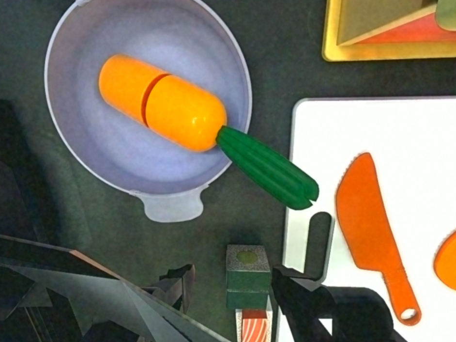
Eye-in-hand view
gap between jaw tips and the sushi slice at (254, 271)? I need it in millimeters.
39 millimeters
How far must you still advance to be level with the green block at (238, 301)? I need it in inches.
1.7 inches
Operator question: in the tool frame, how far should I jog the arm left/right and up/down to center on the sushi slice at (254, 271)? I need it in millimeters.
20 millimeters right, 10 millimeters down
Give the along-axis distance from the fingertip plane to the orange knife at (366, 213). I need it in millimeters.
43 millimeters
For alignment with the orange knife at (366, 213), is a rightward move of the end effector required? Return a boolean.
True
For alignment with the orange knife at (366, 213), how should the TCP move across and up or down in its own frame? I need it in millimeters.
119 millimeters right, 36 millimeters up
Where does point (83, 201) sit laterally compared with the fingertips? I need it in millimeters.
134 millimeters left
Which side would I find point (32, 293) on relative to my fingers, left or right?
Left
